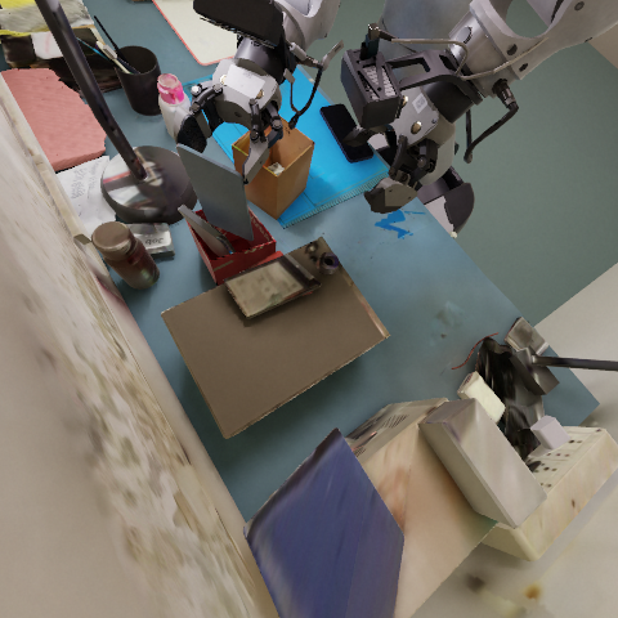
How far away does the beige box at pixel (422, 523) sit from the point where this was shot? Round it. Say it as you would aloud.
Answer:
thirty-two centimetres
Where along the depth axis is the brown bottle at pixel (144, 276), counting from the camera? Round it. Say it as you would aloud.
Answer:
fifty-two centimetres
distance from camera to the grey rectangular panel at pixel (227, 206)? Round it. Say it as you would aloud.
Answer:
forty-two centimetres
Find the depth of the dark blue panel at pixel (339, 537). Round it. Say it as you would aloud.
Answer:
thirty centimetres
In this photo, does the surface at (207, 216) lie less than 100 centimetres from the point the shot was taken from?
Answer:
yep
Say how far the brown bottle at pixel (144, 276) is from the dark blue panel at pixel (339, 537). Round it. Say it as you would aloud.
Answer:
forty-seven centimetres
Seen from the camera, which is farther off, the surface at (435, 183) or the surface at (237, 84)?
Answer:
the surface at (435, 183)
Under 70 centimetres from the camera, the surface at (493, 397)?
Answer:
yep
